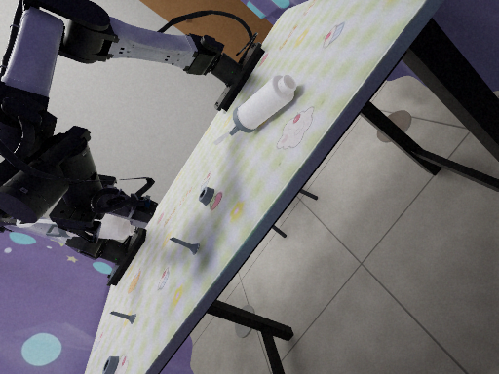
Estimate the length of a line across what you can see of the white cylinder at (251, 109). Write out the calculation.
Physical size: about 4.4 cm
Opposite edges: (245, 101), (263, 122)
Apparent size = sqrt((263 - 245)^2 + (122 - 101)^2) = 28 px
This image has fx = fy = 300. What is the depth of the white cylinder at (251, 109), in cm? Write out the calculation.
Distance = focal length * physical size / apparent size = 300 * 4.4 / 28 = 47.1 cm
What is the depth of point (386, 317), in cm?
94.7
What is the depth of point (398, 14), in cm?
32.5
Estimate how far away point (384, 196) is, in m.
1.186
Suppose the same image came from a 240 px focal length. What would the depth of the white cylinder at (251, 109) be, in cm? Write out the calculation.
Distance = focal length * physical size / apparent size = 240 * 4.4 / 28 = 37.7 cm
